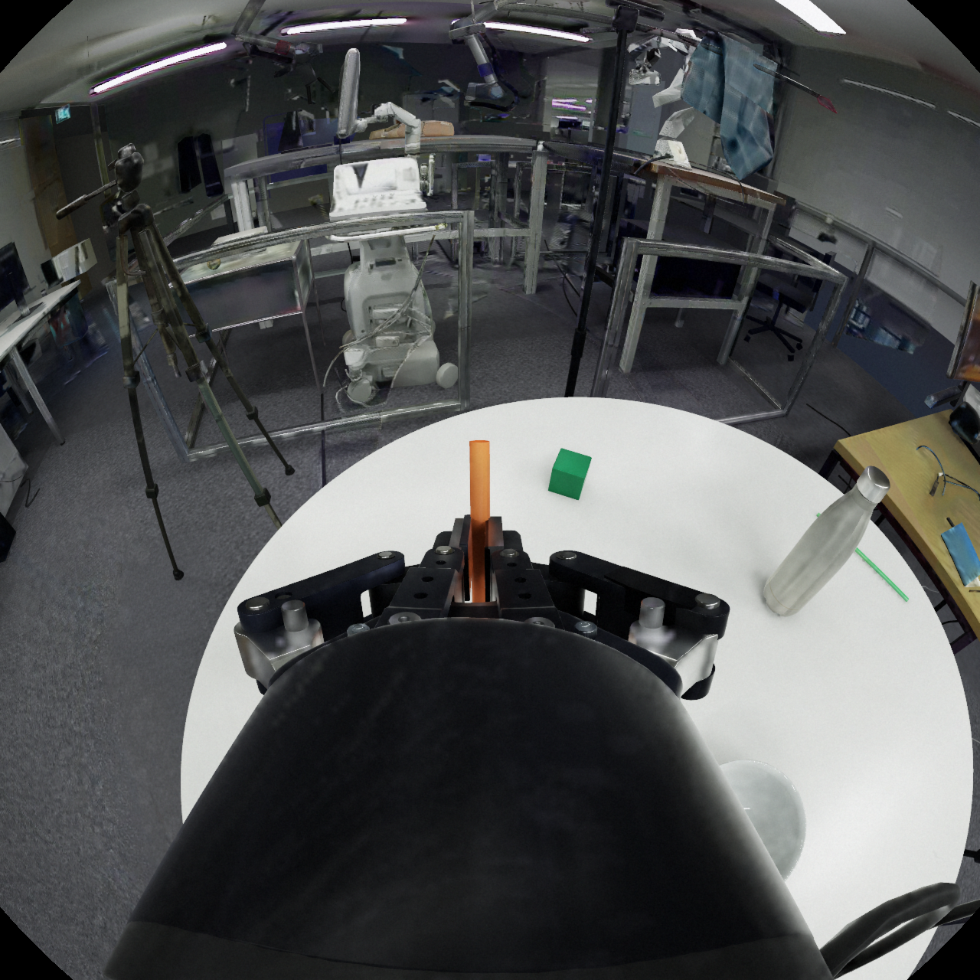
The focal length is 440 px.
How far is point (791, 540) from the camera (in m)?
0.617
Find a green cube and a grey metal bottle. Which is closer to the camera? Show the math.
Green cube: at (563, 472), depth ≈ 63.0 cm
Grey metal bottle: at (817, 570), depth ≈ 43.8 cm
Comparison: 43.8 < 63.0
Closer to the camera: grey metal bottle
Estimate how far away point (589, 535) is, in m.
0.613
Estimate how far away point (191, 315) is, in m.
0.920
